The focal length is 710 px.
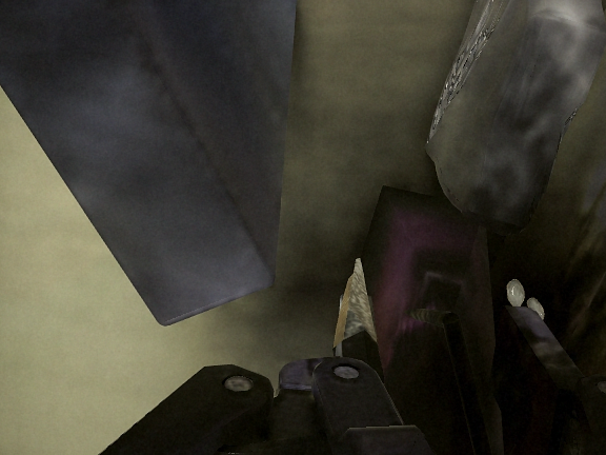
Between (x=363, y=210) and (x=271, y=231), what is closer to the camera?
(x=271, y=231)

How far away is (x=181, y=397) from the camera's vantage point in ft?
0.366

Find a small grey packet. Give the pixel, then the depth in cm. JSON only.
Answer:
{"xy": [511, 96], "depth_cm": 17.1}

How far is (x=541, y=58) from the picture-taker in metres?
0.167

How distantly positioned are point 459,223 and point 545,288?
3.2 centimetres

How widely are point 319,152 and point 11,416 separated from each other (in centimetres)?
17.0

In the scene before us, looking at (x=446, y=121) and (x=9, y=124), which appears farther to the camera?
(x=9, y=124)

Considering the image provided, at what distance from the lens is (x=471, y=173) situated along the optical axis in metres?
0.185

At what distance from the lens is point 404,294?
0.183 m

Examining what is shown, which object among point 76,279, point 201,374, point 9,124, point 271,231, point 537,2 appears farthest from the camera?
point 76,279

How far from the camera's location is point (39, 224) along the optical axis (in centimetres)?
25.3

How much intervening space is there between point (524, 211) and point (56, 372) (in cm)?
19.4

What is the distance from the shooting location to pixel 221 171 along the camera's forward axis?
2.57 inches

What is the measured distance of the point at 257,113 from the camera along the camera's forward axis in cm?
9.0

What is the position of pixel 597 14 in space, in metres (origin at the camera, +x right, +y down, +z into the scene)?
(0.068, -0.050, 0.166)

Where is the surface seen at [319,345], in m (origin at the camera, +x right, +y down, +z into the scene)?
(0.006, 0.046, 0.277)

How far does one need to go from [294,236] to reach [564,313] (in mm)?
96

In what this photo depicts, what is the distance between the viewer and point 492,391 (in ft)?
0.544
